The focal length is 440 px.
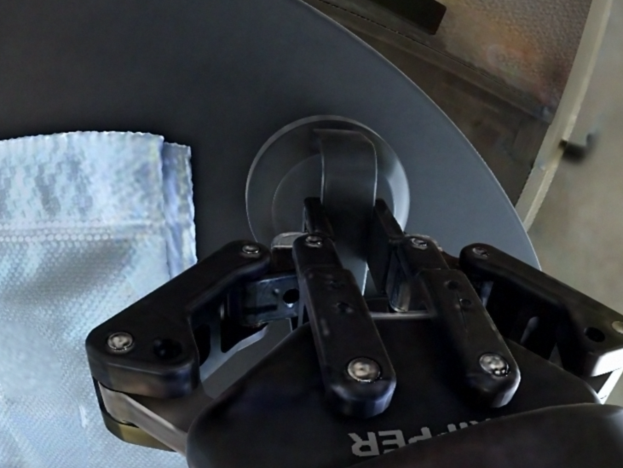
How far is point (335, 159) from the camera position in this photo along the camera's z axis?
153 mm

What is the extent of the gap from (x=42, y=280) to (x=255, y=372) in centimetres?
23.4

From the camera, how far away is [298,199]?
18.5cm

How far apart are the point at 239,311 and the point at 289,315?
0.050 ft

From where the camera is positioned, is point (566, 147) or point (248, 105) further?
point (566, 147)

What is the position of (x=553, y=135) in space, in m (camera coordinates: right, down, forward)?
(0.635, -0.242, 1.007)

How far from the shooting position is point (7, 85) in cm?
20.9

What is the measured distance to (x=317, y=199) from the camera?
0.528 feet

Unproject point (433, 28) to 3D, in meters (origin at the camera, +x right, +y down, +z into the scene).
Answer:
(0.262, -0.419, 0.820)

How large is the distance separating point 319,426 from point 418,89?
0.694 feet

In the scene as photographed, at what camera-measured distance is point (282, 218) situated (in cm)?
18.8

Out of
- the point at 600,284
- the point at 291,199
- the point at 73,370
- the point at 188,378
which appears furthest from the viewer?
the point at 600,284

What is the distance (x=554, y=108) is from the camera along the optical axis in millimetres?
1009

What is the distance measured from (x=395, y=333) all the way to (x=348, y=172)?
0.244 ft

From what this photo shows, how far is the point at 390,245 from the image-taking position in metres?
0.136

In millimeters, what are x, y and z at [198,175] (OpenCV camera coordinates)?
(-64, -33, 242)

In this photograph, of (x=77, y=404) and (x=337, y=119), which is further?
(x=77, y=404)

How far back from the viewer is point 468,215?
0.266 meters

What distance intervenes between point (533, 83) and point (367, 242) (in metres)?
1.057

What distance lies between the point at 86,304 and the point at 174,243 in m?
0.074

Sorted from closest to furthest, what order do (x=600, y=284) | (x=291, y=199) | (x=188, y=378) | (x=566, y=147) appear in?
(x=188, y=378) < (x=291, y=199) < (x=600, y=284) < (x=566, y=147)

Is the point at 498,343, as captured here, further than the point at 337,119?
No

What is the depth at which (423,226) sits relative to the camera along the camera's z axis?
0.872 feet
